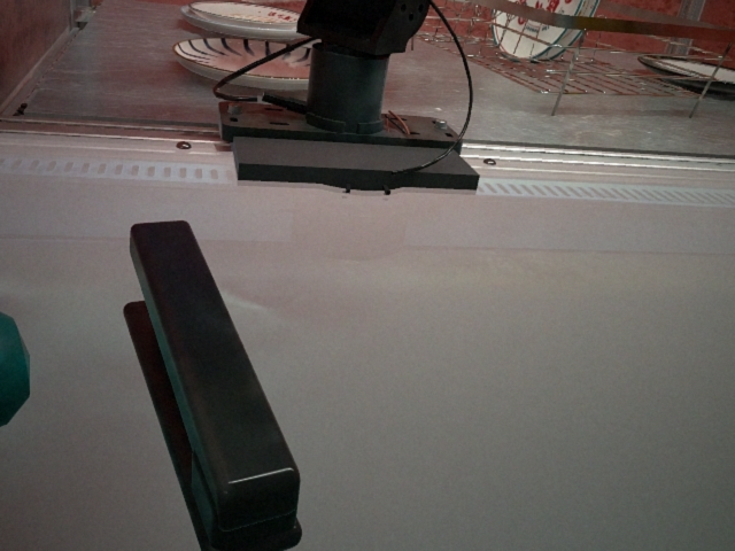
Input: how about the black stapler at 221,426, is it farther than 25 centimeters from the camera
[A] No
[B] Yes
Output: [A]
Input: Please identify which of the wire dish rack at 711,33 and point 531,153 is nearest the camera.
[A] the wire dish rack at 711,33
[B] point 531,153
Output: [B]
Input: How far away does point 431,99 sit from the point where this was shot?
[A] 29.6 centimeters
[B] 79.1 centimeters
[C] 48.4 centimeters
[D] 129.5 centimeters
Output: [B]
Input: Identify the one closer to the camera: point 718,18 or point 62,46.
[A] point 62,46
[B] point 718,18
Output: [A]
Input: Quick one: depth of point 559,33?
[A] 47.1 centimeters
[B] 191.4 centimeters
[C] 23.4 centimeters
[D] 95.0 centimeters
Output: [D]
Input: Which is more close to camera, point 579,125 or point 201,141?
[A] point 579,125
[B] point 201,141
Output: [B]
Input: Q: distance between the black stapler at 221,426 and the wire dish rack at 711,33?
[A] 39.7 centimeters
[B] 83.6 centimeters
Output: [B]
